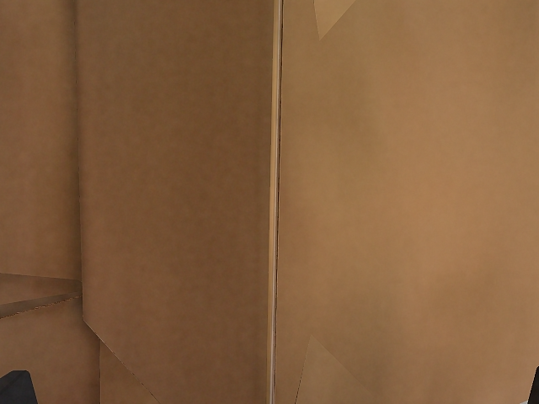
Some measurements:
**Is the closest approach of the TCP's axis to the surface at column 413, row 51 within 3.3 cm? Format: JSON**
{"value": false}

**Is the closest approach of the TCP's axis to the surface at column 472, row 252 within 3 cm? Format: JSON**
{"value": false}

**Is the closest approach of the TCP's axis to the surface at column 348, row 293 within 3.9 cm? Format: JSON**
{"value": true}

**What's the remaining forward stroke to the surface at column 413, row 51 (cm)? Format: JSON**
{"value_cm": 6.5}

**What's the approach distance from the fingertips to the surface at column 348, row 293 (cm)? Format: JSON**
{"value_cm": 3.7}

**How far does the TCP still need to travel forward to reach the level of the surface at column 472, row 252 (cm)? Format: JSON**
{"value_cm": 6.2}

